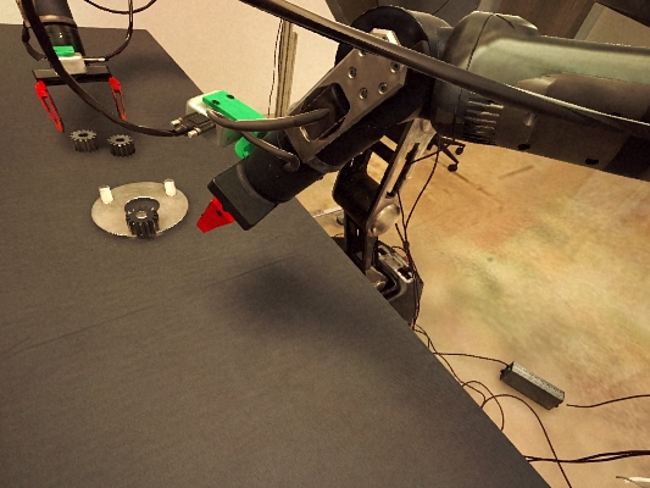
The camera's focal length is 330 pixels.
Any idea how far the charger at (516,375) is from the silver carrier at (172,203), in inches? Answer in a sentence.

In the real scene, the charger at (516,375) and the silver carrier at (172,203) are separated by 57.9 inches, point to point.

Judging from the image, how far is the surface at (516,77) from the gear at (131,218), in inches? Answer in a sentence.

The distance of the surface at (516,77) from the gear at (131,218) is about 19.1 inches.

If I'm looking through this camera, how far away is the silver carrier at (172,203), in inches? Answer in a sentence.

The estimated depth of the silver carrier at (172,203) from the camera is 21.7 inches.

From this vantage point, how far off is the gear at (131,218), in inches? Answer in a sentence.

In camera coordinates, the gear at (131,218) has a depth of 18.6 inches.

